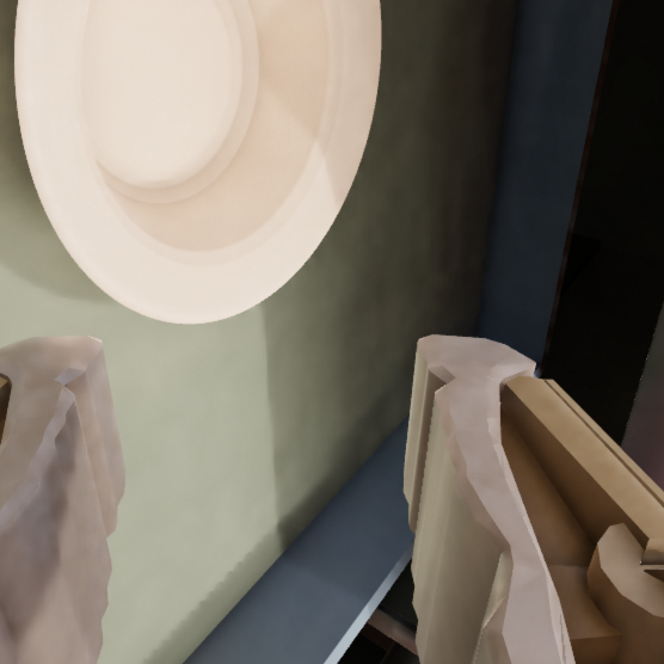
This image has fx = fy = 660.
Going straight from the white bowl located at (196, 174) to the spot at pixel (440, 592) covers 0.202 metres.
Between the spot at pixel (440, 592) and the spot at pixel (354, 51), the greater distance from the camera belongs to the spot at pixel (354, 51).
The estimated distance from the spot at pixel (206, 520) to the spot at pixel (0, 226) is 0.193 metres.
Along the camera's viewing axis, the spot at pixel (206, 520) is 0.330 metres out.
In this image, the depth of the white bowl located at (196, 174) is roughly 0.243 metres.
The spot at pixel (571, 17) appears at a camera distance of 0.436 metres.
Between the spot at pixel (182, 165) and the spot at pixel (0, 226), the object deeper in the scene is the spot at pixel (182, 165).
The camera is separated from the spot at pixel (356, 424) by 0.445 metres.
